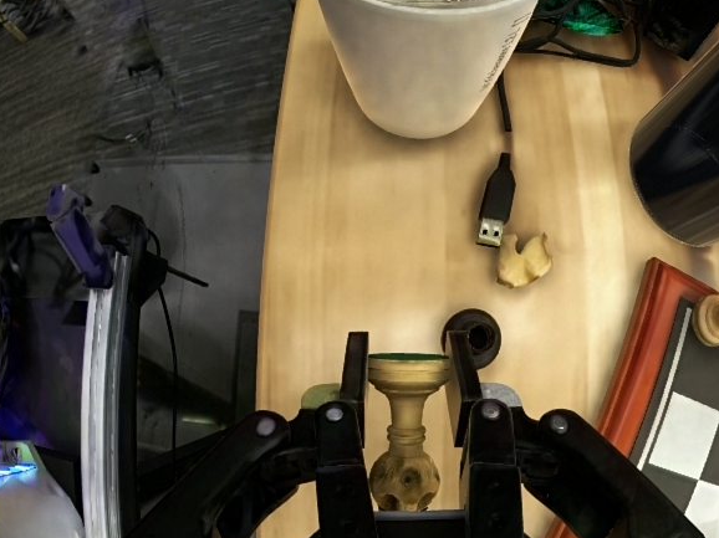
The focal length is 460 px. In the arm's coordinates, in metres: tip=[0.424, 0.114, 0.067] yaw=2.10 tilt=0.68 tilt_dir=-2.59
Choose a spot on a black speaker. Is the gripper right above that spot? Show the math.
Black speaker: at (681, 3)
Where the gripper would land: (402, 352)
Gap right in the image ~ 0.179 m
Gap up in the image ~ 0.207 m
Image right, in the arm's axes = (cos(yaw), sin(yaw)) = (cos(2.10), sin(2.10)) = (-0.505, 0.863)
Image up, in the arm's axes = (-sin(yaw), cos(yaw)) = (-0.863, -0.505)
Move = gap right * image right + gap up * image up = 0.179 * (-0.505, 0.863) + 0.207 * (-0.863, -0.505) = (-0.269, 0.050) m
Target = tip + move = (0.424, 0.114) + (-0.269, 0.050) = (0.155, 0.164) m
Distance to move = sqrt((-0.269)**2 + 0.050**2) = 0.274 m
Lined up (within 0.02 m)? 0.274 >= 0.02, so no
